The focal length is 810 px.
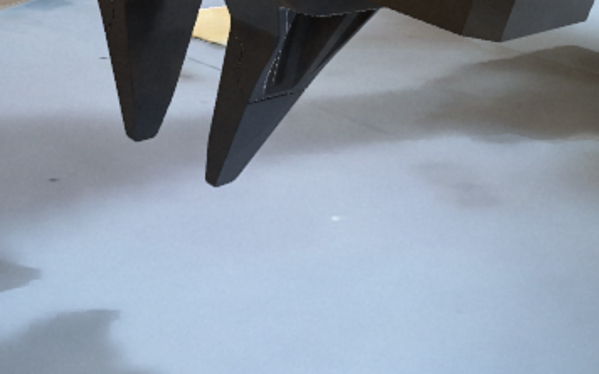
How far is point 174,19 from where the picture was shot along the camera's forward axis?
0.828ft

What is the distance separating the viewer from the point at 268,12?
193 millimetres

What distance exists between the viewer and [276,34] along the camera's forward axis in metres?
0.201

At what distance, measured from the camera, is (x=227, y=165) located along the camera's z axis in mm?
238

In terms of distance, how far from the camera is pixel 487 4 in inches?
6.20

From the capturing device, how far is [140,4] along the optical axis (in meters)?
0.239

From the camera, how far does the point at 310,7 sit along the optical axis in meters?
0.183

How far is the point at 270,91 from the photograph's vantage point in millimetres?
224

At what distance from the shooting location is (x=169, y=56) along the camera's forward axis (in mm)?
256
